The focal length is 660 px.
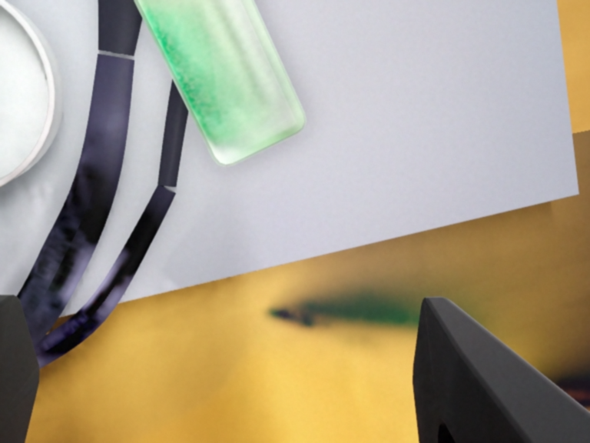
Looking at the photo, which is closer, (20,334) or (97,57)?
(20,334)

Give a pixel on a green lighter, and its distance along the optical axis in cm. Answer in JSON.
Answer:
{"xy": [243, 111], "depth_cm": 16.5}

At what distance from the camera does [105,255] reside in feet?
0.590

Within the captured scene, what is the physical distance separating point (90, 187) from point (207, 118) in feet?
0.119

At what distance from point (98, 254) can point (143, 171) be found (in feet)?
0.085

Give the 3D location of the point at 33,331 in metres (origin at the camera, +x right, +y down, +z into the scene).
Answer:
(-0.070, 0.030, 0.176)

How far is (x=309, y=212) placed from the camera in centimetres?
18.6

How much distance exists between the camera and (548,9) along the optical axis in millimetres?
185

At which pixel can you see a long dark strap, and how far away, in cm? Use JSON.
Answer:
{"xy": [95, 201], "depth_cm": 17.2}

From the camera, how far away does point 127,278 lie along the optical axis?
0.586 ft

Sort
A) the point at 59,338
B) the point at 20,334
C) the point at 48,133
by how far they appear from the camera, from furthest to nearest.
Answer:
the point at 59,338 > the point at 48,133 > the point at 20,334

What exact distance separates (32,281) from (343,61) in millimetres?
102

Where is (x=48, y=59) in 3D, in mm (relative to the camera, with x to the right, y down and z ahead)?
(-58, -38, 155)

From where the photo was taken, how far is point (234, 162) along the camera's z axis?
0.169 meters

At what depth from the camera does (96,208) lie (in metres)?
0.172

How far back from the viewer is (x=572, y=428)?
1.89 inches

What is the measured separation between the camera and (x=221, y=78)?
163 mm

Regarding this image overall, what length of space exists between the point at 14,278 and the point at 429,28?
0.434 feet

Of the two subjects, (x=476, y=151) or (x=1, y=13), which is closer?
(x=1, y=13)
